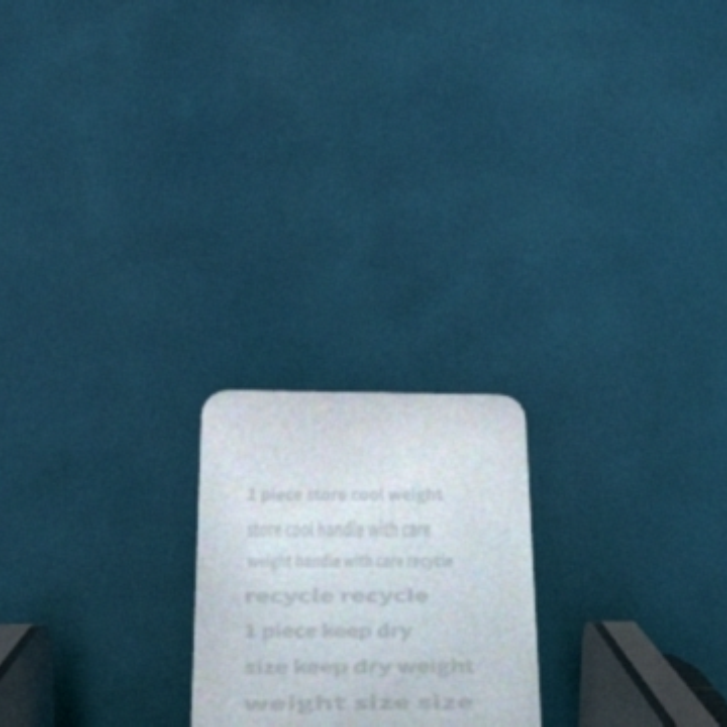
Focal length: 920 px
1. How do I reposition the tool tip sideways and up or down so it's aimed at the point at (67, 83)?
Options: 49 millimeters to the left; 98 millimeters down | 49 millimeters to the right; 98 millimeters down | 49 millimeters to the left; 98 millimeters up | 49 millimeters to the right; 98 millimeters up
49 millimeters to the left; 98 millimeters up
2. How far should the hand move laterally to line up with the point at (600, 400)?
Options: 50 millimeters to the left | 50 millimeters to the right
50 millimeters to the right
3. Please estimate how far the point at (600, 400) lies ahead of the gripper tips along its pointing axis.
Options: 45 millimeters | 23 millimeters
23 millimeters
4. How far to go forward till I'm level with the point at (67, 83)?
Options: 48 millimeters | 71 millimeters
48 millimeters
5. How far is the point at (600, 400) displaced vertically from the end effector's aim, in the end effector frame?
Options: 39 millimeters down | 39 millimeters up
39 millimeters up
